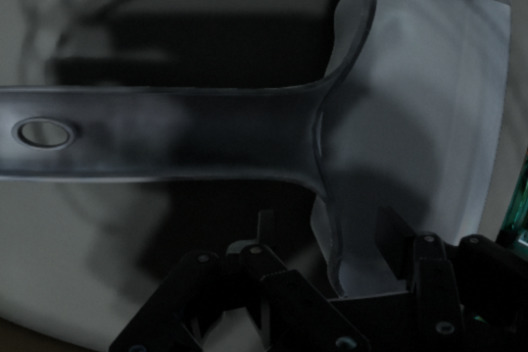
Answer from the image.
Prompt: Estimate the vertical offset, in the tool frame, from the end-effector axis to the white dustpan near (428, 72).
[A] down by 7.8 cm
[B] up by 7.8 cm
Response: B

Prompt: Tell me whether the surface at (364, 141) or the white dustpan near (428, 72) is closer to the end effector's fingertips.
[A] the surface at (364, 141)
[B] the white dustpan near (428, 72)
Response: A

